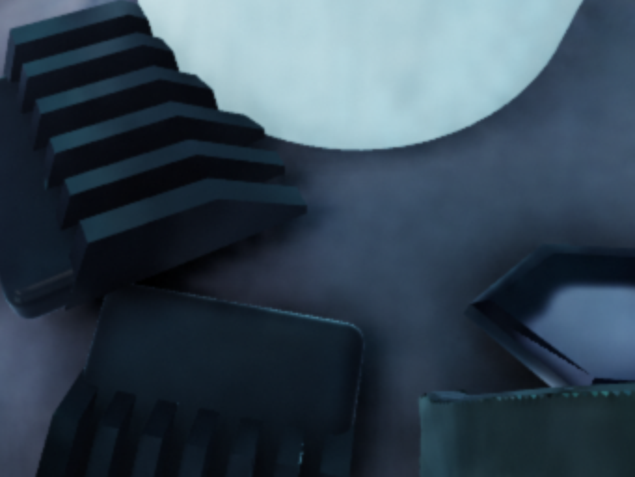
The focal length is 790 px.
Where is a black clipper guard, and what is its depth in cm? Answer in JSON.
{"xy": [69, 228], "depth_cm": 9.9}
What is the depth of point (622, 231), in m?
0.107
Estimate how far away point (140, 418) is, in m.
0.095
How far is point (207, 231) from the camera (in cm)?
10.0
